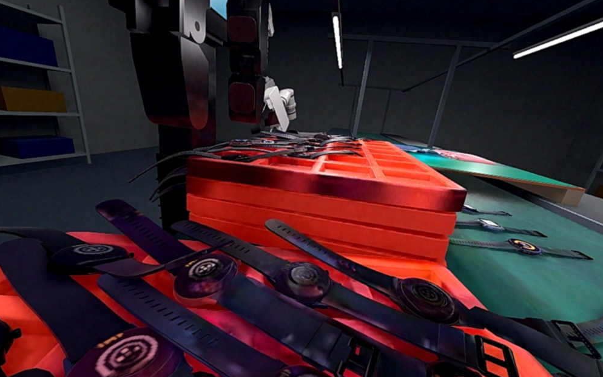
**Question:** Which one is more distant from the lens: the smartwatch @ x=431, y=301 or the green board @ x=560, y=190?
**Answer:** The green board.

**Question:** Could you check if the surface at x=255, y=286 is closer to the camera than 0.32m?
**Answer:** Yep.

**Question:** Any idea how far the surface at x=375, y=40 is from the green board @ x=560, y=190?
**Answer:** Approximately 1.378m.

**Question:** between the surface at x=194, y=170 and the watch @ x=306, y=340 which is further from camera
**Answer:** The surface at x=194, y=170.

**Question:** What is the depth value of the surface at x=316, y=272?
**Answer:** Approximately 0.168m.

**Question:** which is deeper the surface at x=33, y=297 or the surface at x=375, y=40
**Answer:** The surface at x=375, y=40.

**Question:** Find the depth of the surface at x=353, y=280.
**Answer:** Approximately 0.173m.

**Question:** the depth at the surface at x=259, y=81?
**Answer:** Approximately 0.247m.

